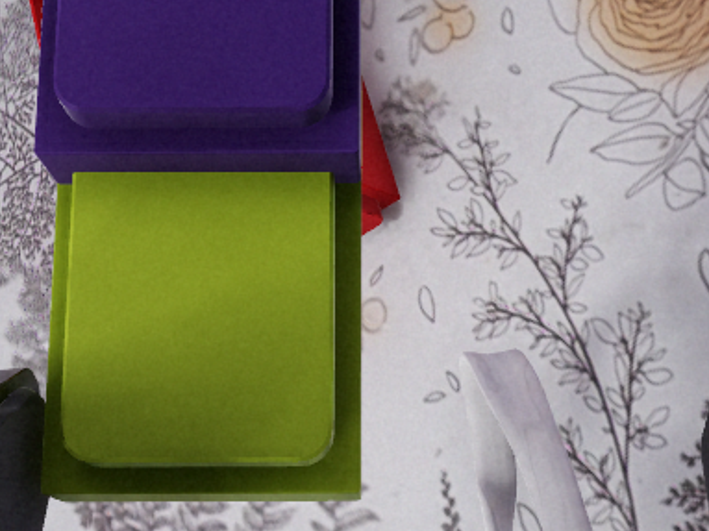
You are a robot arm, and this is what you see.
[INFO] closest to lens, the blue shoe seen at (500, 437) or the yellow-green rectangular block seen at (178, 402): the yellow-green rectangular block
[INFO] point (50, 4) z distance from camera: 14.0 centimeters
[INFO] viewer distance to point (650, 265): 26.2 centimeters
[INFO] point (60, 528) depth from viewpoint: 34.7 centimeters
[INFO] 3D dist the blue shoe seen at (500, 437) to the yellow-green rectangular block seen at (178, 402): 11.7 centimeters
[INFO] est. distance point (687, 169) to point (650, 265): 1.9 centimeters
